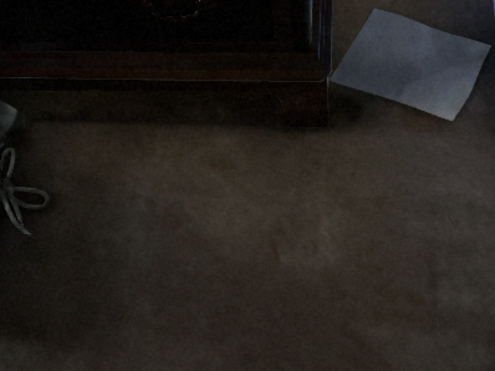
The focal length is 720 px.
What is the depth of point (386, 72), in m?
0.96
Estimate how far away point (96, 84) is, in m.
0.91
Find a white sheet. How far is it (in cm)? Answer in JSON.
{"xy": [418, 81], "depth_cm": 93.6}
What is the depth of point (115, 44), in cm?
86.1
